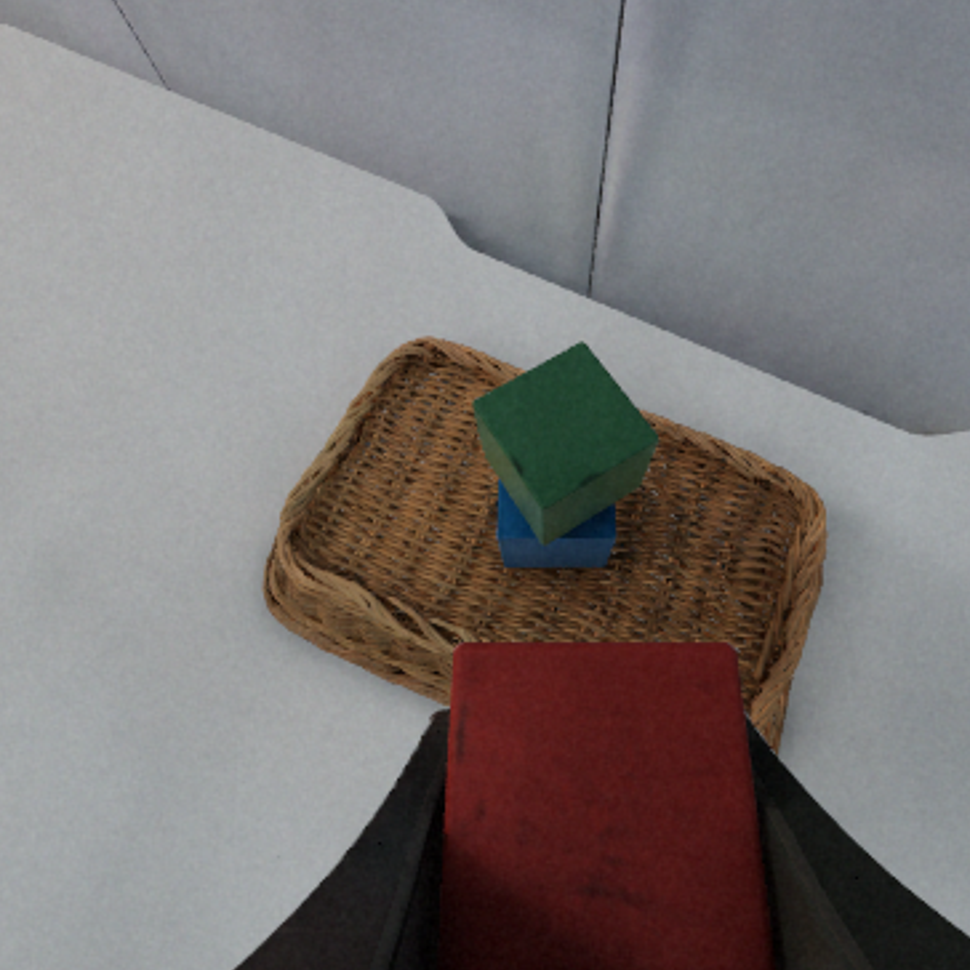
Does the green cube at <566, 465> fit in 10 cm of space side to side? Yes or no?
yes
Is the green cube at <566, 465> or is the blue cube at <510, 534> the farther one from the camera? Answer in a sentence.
In terms of distance to the camera, between the green cube at <566, 465> and the blue cube at <510, 534> the larger belongs to the blue cube.
